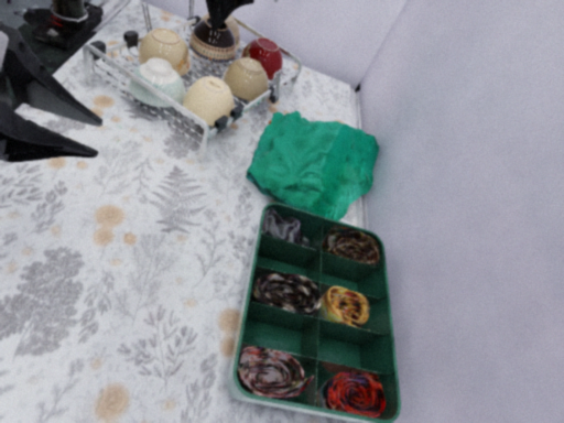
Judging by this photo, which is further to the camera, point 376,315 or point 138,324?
point 376,315

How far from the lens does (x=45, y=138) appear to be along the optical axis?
306 mm

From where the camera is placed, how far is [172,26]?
0.834 metres

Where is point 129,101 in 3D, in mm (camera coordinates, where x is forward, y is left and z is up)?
(732, 331, 238)

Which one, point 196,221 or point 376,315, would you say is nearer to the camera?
point 376,315

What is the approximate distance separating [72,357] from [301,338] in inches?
12.70

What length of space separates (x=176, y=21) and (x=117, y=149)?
21.76 inches

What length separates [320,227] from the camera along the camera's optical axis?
624 millimetres

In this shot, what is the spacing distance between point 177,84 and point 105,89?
173mm

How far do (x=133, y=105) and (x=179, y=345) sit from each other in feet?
1.703

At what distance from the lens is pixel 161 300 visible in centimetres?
51.2

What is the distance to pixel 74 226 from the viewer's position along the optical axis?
533mm

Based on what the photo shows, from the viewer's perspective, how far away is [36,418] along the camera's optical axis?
0.389 m

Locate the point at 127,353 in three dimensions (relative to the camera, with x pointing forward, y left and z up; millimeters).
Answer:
(456, 210, -192)

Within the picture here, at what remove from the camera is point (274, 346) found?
526mm

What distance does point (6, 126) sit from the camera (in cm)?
26.1

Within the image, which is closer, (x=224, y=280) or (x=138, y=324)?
(x=138, y=324)
